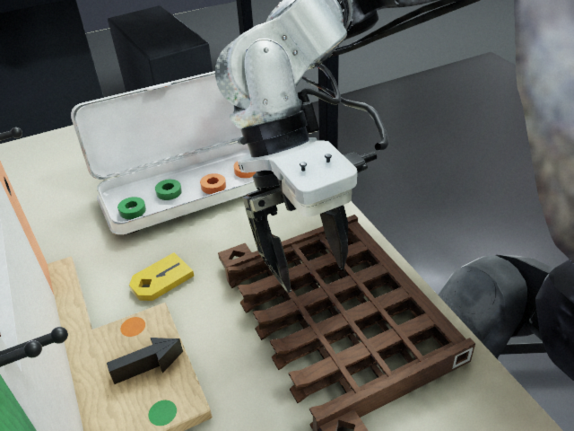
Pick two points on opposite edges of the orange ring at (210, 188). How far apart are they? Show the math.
Real size ≈ 3.0 cm
Opposite edges: (200, 183), (225, 183)
Apparent size = 225 - 200 = 25 px
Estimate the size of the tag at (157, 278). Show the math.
Real size ≈ 5.8 cm
Opposite edges: (133, 293), (184, 263)
Apparent size = sqrt((184 - 133)^2 + (293 - 263)^2) = 59 px
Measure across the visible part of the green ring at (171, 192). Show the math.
Real size ≈ 2.9 cm
Opposite edges: (156, 192), (181, 187)
Apparent size = sqrt((181 - 156)^2 + (192 - 187)^2) = 25 px
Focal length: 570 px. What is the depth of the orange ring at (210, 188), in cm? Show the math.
Distance = focal length * real size / apparent size = 570 * 3.0 / 25 = 68.4 cm
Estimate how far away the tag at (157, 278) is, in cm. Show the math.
Distance = focal length * real size / apparent size = 570 * 5.8 / 59 = 56.0 cm
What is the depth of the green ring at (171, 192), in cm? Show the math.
Distance = focal length * real size / apparent size = 570 * 2.9 / 25 = 66.1 cm
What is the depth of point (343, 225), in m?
0.476
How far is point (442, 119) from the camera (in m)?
2.219
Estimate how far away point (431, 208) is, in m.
1.813
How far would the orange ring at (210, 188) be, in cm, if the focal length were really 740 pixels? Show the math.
Distance = focal length * real size / apparent size = 740 * 3.0 / 25 = 88.8 cm
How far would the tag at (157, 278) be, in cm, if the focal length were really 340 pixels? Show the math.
Distance = focal length * real size / apparent size = 340 * 5.8 / 59 = 33.4 cm
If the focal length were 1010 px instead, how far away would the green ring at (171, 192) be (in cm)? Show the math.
Distance = focal length * real size / apparent size = 1010 * 2.9 / 25 = 117.2 cm
